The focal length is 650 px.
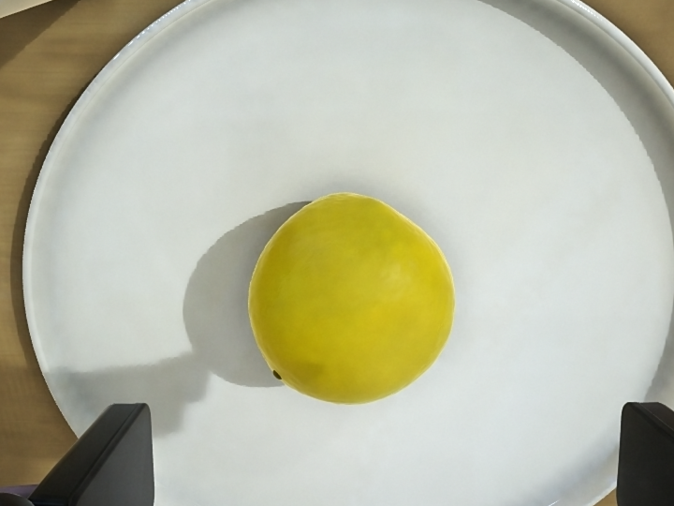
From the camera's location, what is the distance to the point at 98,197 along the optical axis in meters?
0.244

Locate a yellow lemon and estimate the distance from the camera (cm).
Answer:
[358, 272], 19.5 cm

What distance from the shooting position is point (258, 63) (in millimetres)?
226

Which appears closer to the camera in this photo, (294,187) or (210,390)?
(294,187)

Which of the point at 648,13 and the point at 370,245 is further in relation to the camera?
the point at 648,13

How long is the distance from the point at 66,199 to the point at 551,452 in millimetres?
234

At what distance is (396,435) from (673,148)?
0.162m

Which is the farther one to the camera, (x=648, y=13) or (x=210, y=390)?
(x=210, y=390)

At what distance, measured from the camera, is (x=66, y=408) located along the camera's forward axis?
0.875 ft

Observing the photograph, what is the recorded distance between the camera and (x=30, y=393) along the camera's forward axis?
0.286 metres

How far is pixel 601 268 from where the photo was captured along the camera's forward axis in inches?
10.18

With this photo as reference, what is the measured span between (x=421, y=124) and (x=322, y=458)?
0.157 m

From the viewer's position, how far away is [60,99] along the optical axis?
23.5 cm

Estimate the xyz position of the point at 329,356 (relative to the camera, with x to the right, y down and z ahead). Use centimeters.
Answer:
(-0.2, 3.2, 20.1)

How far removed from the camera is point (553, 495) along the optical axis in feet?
0.987

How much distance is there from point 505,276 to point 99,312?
16.4 centimetres

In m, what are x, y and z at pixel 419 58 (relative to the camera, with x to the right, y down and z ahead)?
(0.029, -0.067, 0.226)

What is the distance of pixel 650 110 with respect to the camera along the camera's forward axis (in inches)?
9.11
